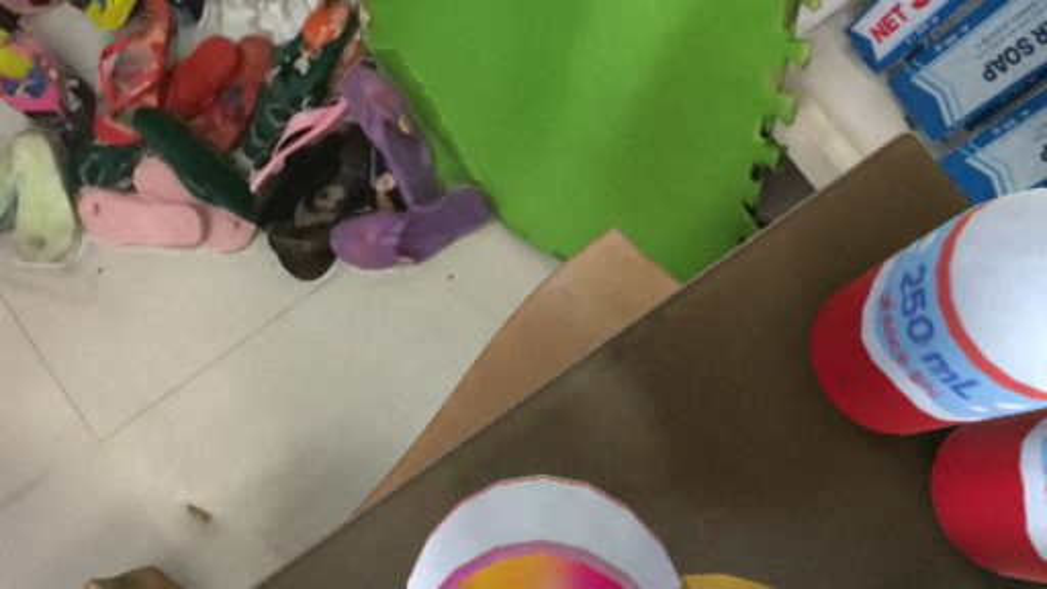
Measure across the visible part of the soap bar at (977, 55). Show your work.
Actual span ≈ 6.5 cm
Endpoints: (954, 26), (1006, 93)
Apparent span = √((1006 − 954)² + (93 − 26)²) = 85 px
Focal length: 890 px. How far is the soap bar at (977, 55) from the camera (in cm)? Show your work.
Distance = focal length × actual span ÷ apparent span = 890 × 6.5 ÷ 85 = 68.1 cm
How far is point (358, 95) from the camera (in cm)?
119.2
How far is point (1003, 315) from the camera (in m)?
0.18
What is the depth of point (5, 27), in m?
1.23
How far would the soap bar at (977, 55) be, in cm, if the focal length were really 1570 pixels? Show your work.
Distance = focal length × actual span ÷ apparent span = 1570 × 6.5 ÷ 85 = 120.1 cm
